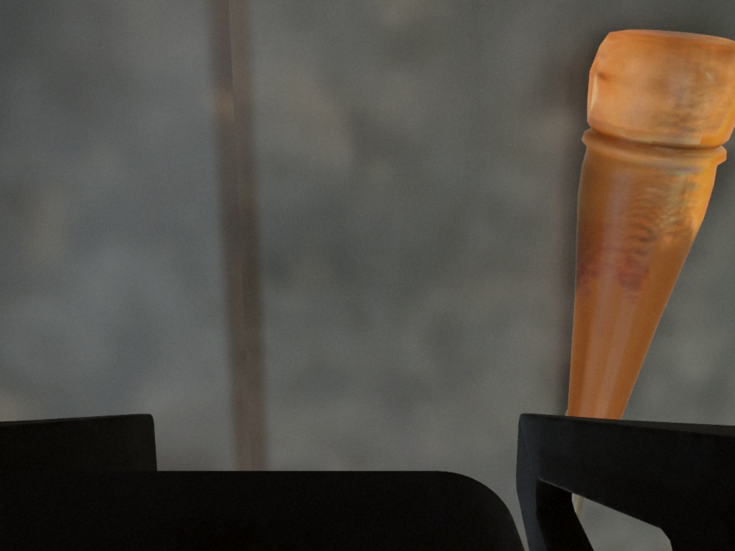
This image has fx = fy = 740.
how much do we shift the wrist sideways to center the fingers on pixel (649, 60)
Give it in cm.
7.1 centimetres to the right, more or less.
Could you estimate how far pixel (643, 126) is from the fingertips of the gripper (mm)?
Approximately 107 millimetres.
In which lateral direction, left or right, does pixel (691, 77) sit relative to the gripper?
Confirmed: right.
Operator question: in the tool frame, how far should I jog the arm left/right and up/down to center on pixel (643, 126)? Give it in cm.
Move 7.1 centimetres to the right and 5.6 centimetres up.
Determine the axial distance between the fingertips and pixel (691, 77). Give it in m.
0.053 metres more.
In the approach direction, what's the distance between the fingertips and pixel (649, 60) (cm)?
Looks like 5.6 centimetres.
